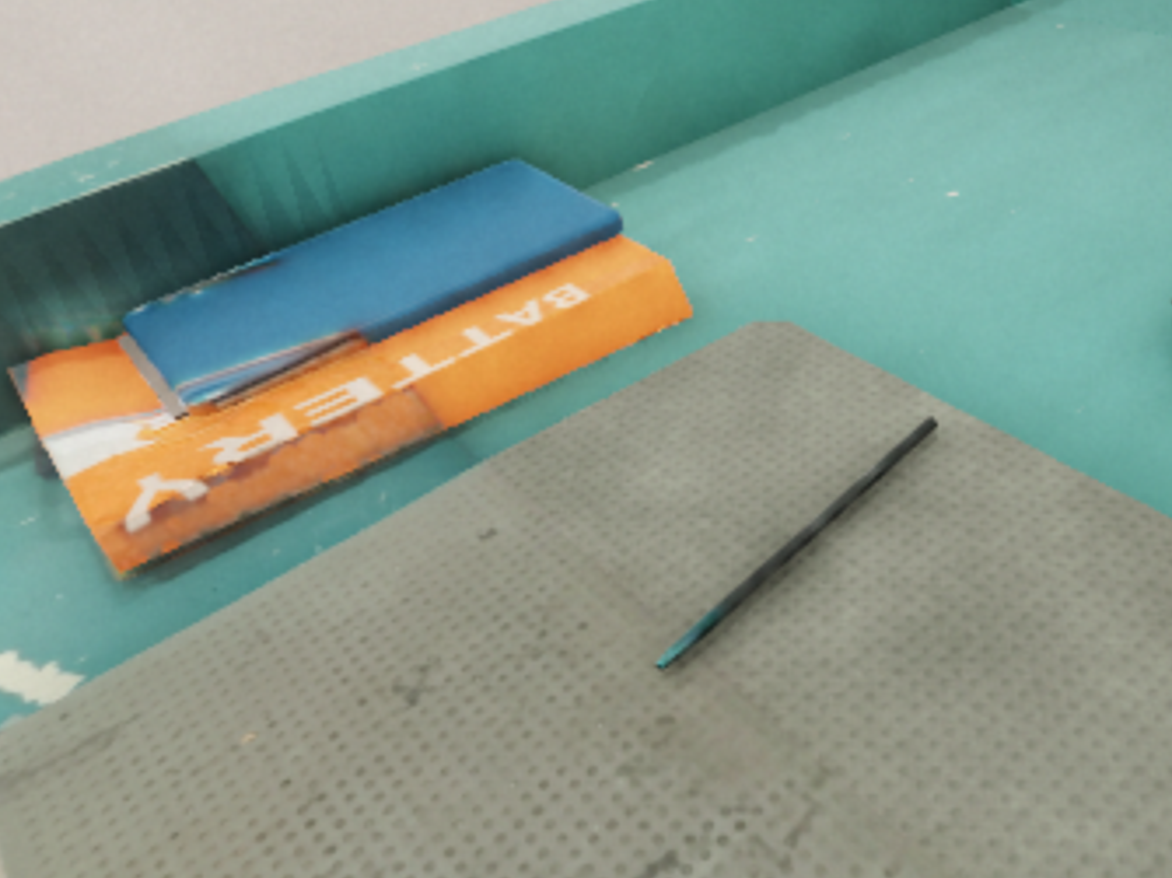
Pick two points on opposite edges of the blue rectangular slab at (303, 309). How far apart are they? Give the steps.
Actual size ≈ 16.0 cm
Endpoints: (142, 374), (587, 196)
Size in pixels = √((587 − 142)² + (374 − 196)²) = 479 px
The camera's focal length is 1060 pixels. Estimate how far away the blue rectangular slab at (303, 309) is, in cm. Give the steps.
Distance from the camera = focal length × actual size ÷ size in pixels = 1060 × 16.0 ÷ 479 = 35.4 cm
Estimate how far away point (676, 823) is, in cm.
21.4
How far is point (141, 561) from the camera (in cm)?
29.5
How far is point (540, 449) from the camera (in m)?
0.32
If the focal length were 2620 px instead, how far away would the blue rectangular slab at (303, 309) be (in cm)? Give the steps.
Distance from the camera = focal length × actual size ÷ size in pixels = 2620 × 16.0 ÷ 479 = 87.5 cm
